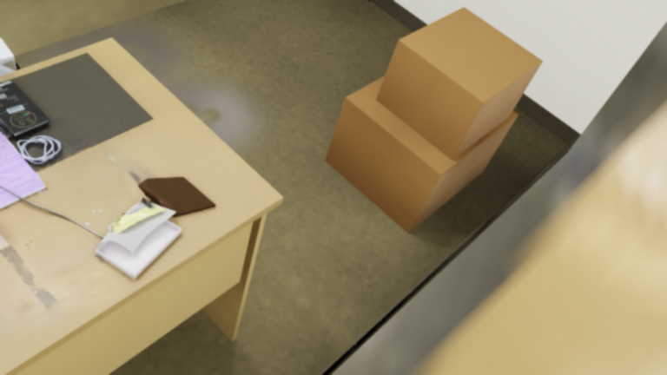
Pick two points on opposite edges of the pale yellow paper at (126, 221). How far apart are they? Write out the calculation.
True size ≈ 11.9 cm
Edges: (109, 230), (158, 206)
Apparent size = √((158 - 109)² + (230 - 206)²) = 55 px
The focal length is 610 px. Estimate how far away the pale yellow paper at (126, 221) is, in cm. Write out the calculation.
Depth = focal length × true size / apparent size = 610 × 11.9 / 55 = 132.0 cm
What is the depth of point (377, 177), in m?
2.531
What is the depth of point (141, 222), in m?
1.335
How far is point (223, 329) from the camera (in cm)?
206.8
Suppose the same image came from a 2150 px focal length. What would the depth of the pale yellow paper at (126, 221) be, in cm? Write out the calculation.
Depth = focal length × true size / apparent size = 2150 × 11.9 / 55 = 465.2 cm
